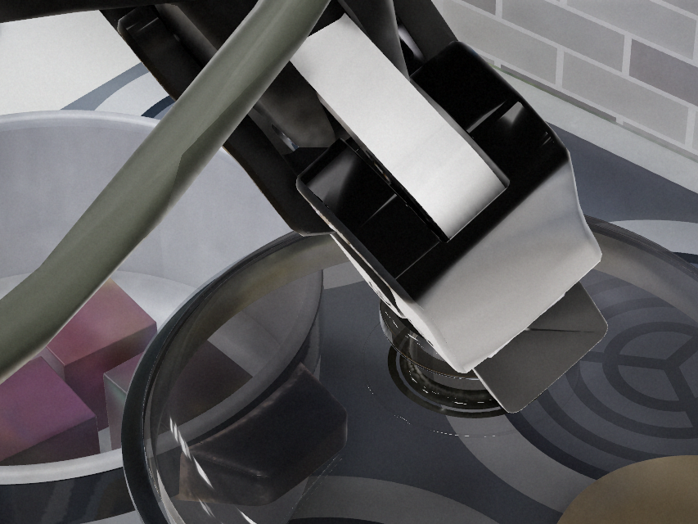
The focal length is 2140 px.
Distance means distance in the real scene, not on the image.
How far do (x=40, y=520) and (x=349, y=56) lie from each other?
0.19m

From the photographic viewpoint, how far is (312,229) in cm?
30.1

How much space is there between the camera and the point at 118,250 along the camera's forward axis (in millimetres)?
152

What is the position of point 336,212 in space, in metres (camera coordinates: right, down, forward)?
(-0.001, -0.006, 0.257)

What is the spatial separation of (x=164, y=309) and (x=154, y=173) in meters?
0.39

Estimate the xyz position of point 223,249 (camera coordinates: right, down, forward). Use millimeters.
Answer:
(-30, -3, 519)

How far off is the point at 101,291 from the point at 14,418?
4.6 centimetres

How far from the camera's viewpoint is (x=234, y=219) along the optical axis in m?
0.51

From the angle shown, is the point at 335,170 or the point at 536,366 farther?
the point at 536,366

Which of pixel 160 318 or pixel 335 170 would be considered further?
pixel 160 318

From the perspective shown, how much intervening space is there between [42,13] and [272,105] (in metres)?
0.03

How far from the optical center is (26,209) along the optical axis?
52.7cm

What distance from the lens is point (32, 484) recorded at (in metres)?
0.42

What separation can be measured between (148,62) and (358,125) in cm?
3.6

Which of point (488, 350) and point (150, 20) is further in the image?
point (488, 350)

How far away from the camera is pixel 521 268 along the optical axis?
0.27 m

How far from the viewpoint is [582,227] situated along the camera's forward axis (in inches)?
11.03

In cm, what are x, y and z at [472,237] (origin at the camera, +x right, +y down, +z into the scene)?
(1.5, -0.3, 25.2)

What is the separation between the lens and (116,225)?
15.2cm

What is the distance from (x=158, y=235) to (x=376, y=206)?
0.916ft

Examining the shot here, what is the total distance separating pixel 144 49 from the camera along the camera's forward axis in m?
0.28

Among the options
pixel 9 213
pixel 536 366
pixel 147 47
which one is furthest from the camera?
pixel 9 213

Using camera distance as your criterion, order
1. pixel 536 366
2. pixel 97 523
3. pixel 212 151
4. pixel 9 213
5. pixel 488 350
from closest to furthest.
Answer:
pixel 212 151 → pixel 488 350 → pixel 536 366 → pixel 97 523 → pixel 9 213
